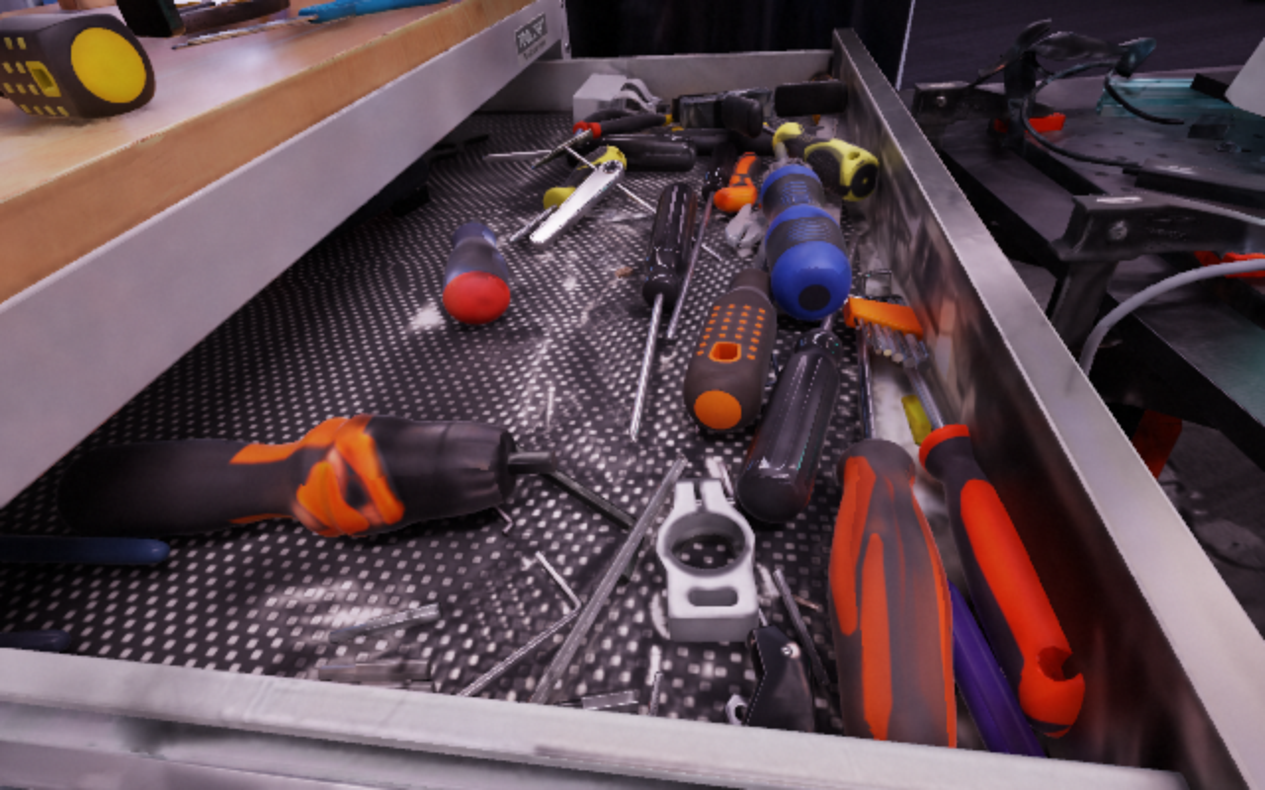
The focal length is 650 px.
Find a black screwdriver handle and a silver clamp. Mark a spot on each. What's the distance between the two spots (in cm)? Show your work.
Black screwdriver handle: at (769, 465), depth ~ 20.5 cm
Silver clamp: at (734, 597), depth ~ 18.6 cm
Offset in the image plane ~ 3.8 cm
Depth offset = 20.5 - 18.6 = 1.9 cm
Straight-line distance = sqrt(offset in the image plane**2 + depth offset**2) = sqrt(3.8**2 + 1.9**2) = 4.2 cm
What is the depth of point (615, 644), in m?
0.187
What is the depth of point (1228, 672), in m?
0.114
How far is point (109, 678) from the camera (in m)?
0.140
